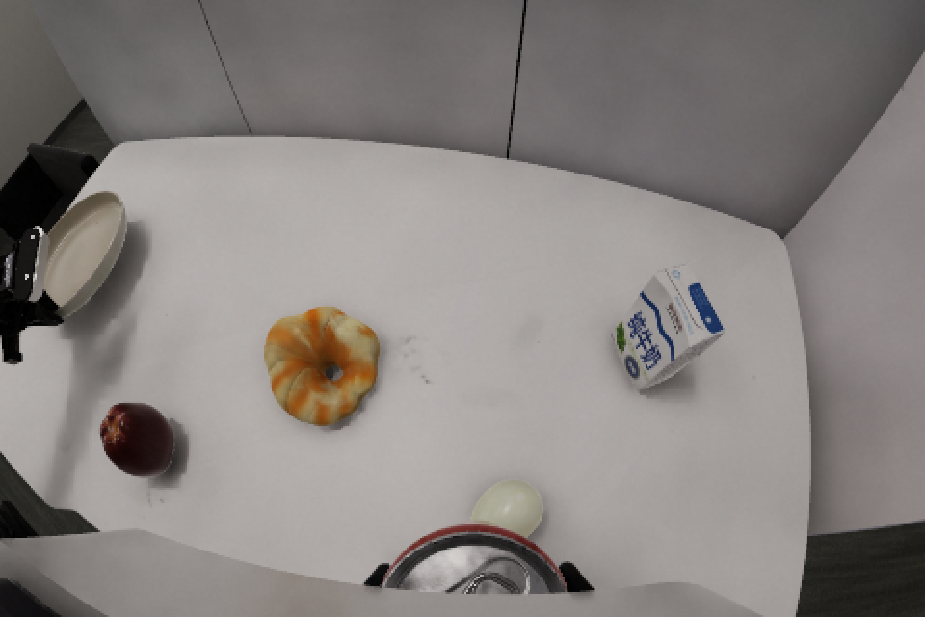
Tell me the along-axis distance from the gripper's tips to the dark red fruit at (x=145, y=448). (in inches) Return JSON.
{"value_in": 5.5}

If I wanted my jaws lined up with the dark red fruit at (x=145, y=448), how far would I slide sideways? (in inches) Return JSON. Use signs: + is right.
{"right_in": -11.5}

